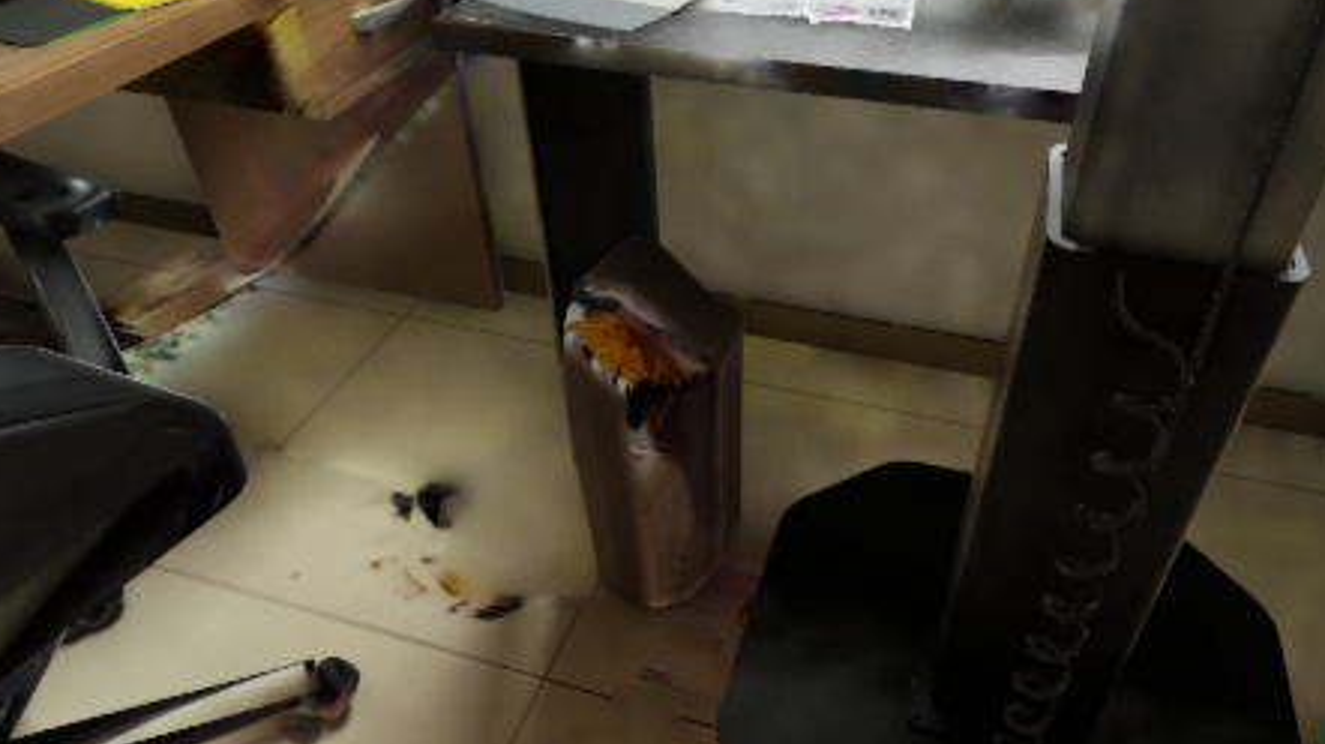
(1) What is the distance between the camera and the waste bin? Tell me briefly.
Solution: From the viewpoint of this photo, the waste bin is 1.091 m away.
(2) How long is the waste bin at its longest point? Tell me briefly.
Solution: The physical length of the waste bin comes to roughly 0.494 m.
